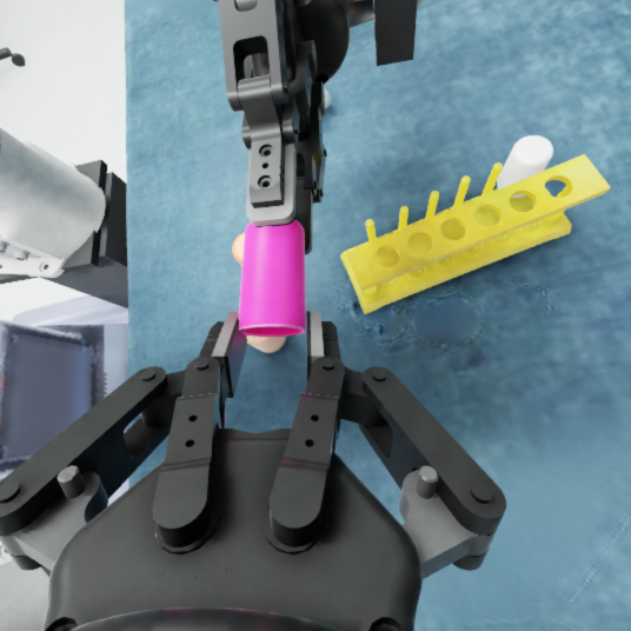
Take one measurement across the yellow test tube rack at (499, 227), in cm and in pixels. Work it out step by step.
Actual size ≈ 23.3 cm
Edges: (347, 271), (599, 172)
Size in the image = √((599 − 347)² + (271 − 172)²) = 271 px
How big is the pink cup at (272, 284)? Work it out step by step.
Actual size ≈ 5.6 cm
Edges: (272, 226), (272, 336)
Size in the image = 336 − 226 = 110 px
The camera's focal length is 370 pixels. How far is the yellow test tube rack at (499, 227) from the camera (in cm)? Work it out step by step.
Distance = focal length × actual size ÷ size in the image = 370 × 23.3 ÷ 271 = 31.8 cm
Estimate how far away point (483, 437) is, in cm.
35.6
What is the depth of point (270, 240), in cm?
16.6
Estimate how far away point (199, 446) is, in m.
0.100
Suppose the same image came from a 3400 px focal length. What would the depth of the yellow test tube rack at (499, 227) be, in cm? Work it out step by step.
Distance = focal length × actual size ÷ size in the image = 3400 × 23.3 ÷ 271 = 292.3 cm
